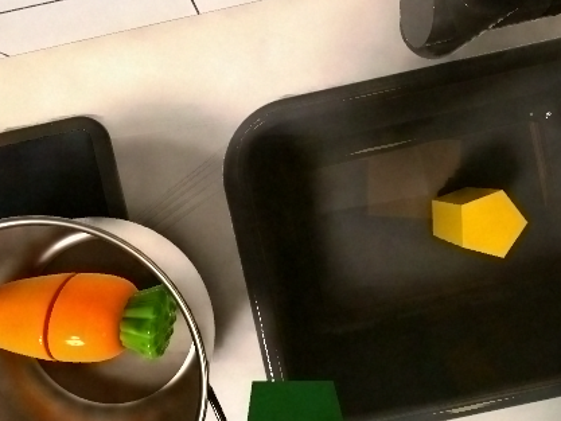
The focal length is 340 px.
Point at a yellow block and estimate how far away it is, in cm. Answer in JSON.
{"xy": [490, 229], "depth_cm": 19.9}
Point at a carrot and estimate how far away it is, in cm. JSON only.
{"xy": [100, 305], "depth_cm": 14.0}
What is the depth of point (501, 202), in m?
0.198
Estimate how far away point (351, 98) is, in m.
0.170
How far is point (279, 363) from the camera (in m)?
0.175
